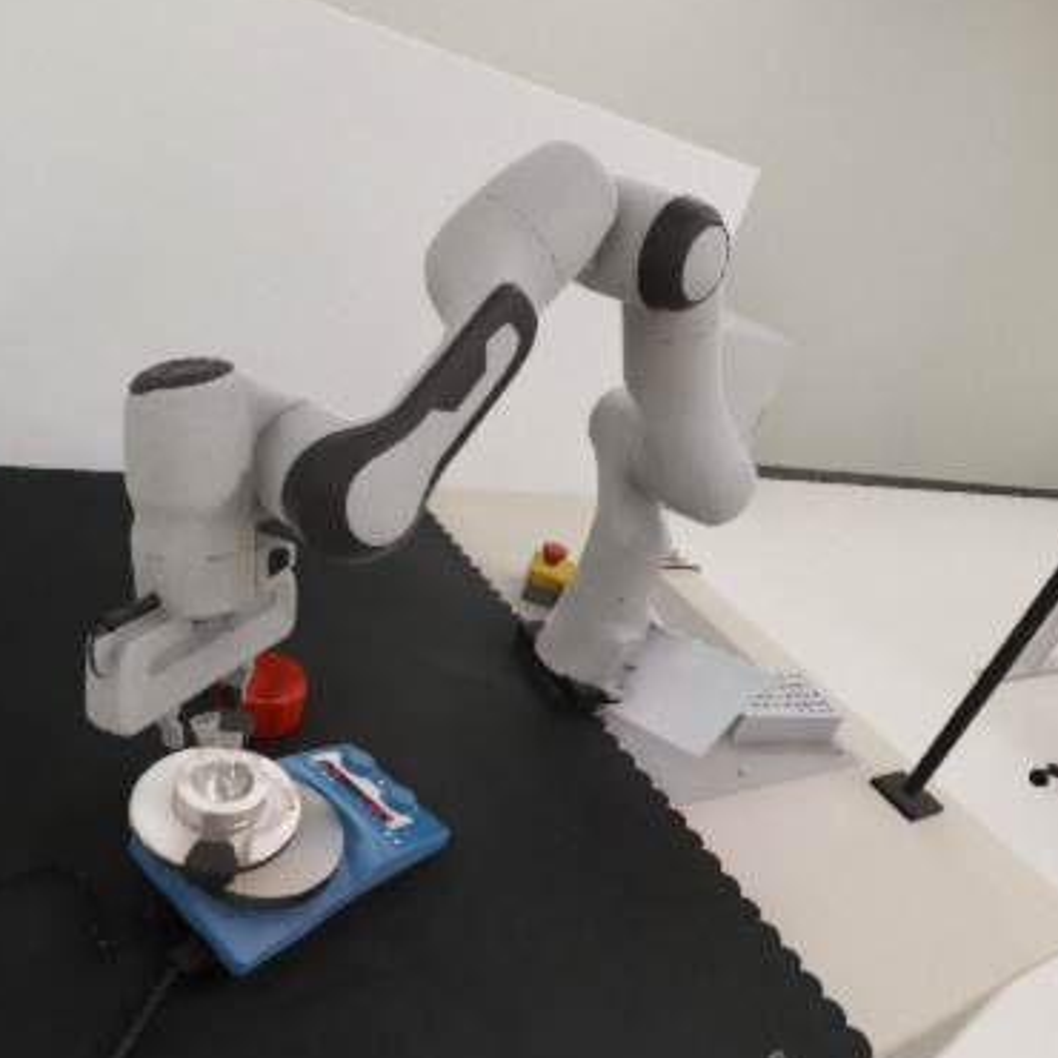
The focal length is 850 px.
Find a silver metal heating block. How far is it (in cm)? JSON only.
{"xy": [207, 853], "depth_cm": 66.8}
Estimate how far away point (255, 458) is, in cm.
63.1
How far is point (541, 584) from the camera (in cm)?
138.6
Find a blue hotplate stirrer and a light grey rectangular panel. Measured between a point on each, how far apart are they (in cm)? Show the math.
Blue hotplate stirrer: at (284, 899), depth ≈ 69.9 cm
Light grey rectangular panel: at (701, 696), depth ≈ 118.2 cm
Difference across the image ≈ 46.5 cm
Depth difference = 118.2 - 69.9 = 48.3 cm
Straight-line distance = √(difference across the image² + depth difference²) = √(46.5² + 48.3²) = 67.0 cm
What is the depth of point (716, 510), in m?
1.002
